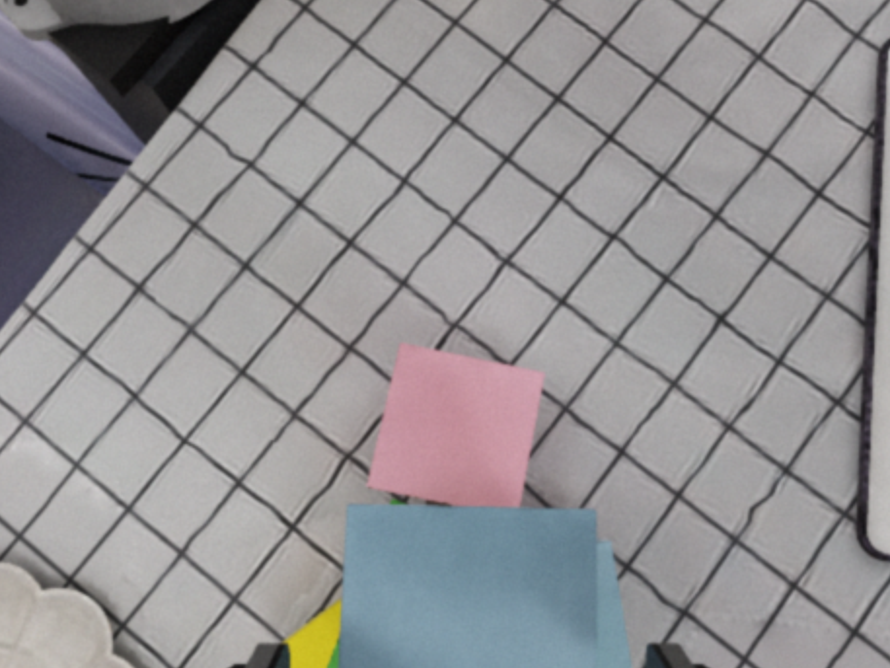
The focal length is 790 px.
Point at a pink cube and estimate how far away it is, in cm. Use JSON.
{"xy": [433, 423], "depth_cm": 36.4}
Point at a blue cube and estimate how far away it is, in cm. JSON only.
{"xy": [470, 653], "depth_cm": 21.4}
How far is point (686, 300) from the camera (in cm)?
44.3
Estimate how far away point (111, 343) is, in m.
0.441
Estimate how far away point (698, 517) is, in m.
0.425
